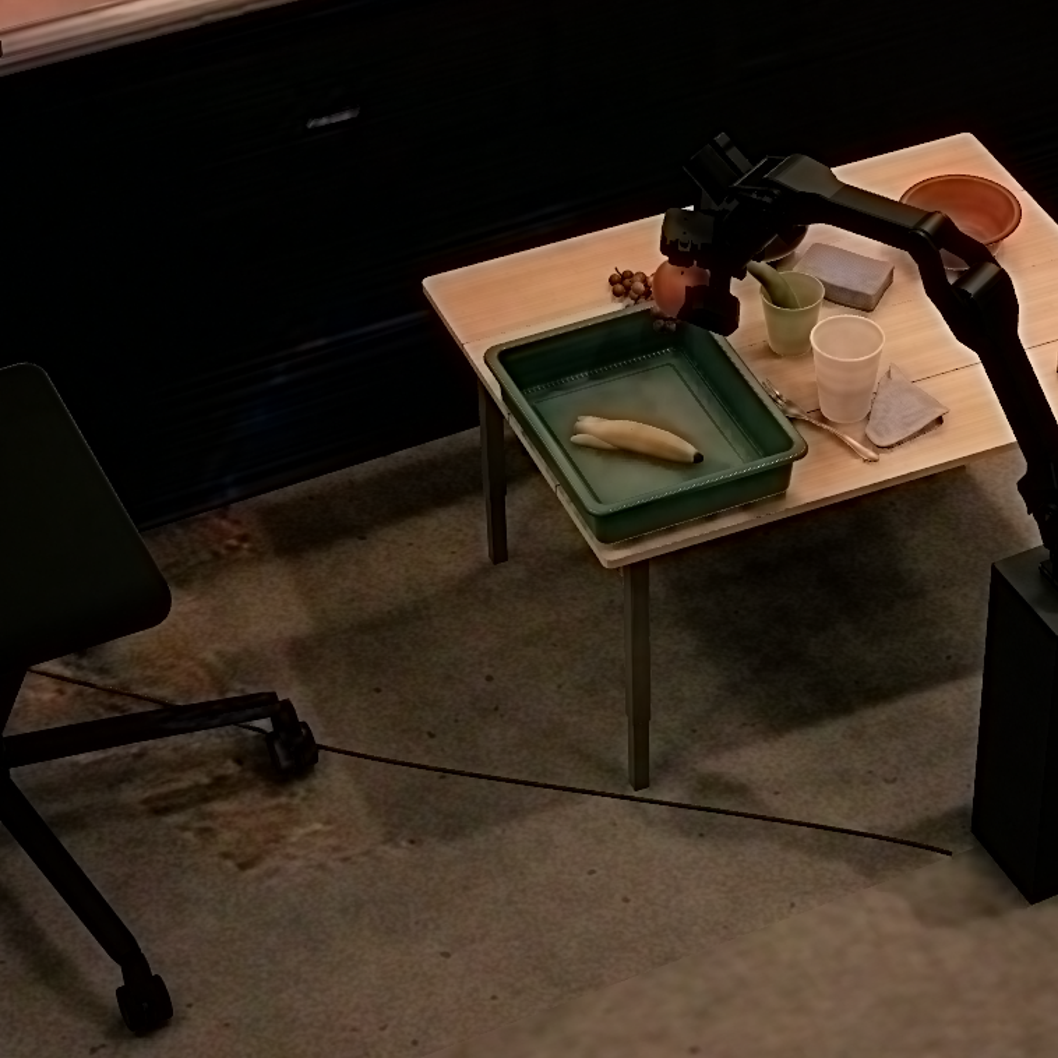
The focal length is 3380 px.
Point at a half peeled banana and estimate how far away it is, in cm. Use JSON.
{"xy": [614, 430], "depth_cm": 401.7}
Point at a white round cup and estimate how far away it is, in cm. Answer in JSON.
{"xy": [859, 346], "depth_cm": 408.2}
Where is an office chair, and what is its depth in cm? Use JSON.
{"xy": [57, 563], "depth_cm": 380.4}
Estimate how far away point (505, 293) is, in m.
4.273
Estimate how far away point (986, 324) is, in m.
3.688
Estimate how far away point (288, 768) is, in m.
4.228
